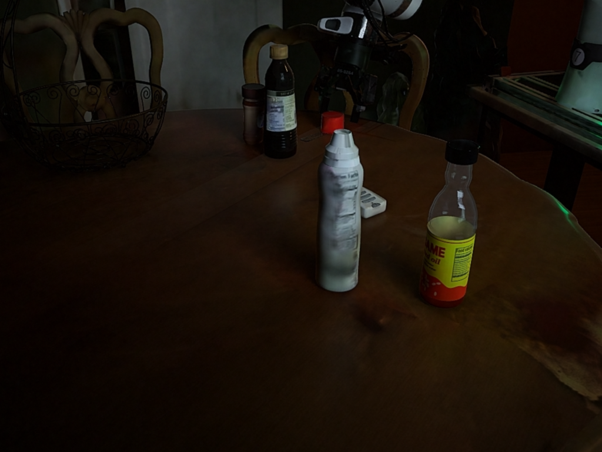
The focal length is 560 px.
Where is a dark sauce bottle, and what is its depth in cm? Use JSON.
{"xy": [286, 138], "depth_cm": 107.8}
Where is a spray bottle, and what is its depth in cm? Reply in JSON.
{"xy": [335, 222], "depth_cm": 67.0}
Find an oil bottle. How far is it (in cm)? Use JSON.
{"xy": [448, 234], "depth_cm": 63.4}
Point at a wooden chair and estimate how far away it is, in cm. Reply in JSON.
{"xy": [81, 31], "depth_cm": 165.5}
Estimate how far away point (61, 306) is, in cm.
69.3
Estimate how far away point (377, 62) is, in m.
2.795
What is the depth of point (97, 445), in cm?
51.3
